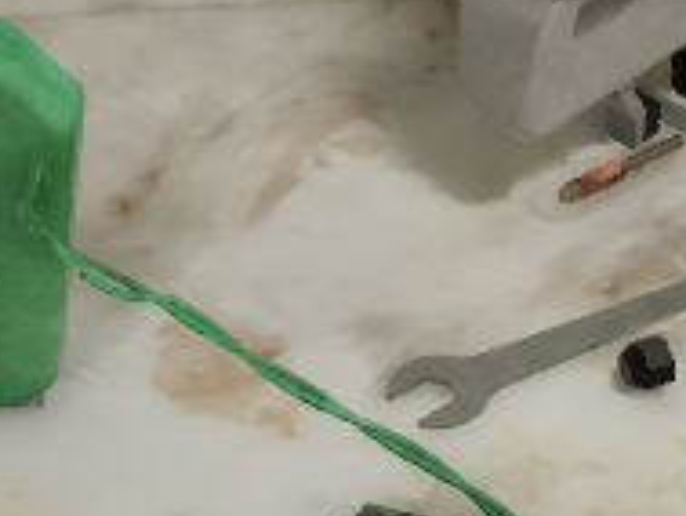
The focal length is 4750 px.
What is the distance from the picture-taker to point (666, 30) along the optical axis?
1878mm

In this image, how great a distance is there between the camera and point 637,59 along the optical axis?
1873 mm

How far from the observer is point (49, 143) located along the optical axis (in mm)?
1726

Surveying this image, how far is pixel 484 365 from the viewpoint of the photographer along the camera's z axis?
5.969 ft

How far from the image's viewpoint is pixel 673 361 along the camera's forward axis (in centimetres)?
179.9

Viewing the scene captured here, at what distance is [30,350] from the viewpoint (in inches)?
70.52
